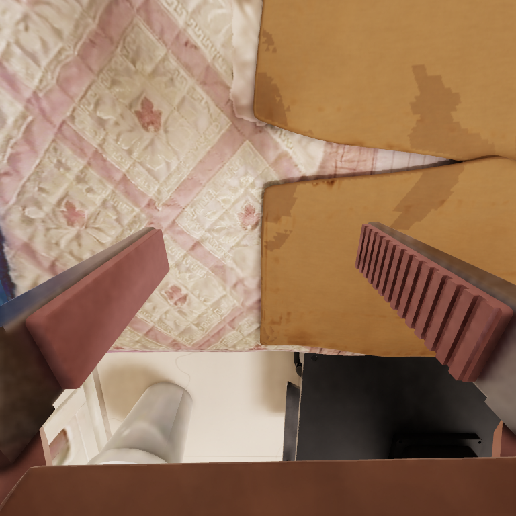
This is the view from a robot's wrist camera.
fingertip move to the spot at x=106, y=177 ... left 5.7in, then up 0.7in, then forward 4.9in
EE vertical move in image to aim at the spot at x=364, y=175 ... up
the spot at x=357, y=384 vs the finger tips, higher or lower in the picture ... lower
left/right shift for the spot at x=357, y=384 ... right 7.5in
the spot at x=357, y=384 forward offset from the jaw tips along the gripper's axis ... 7.2in
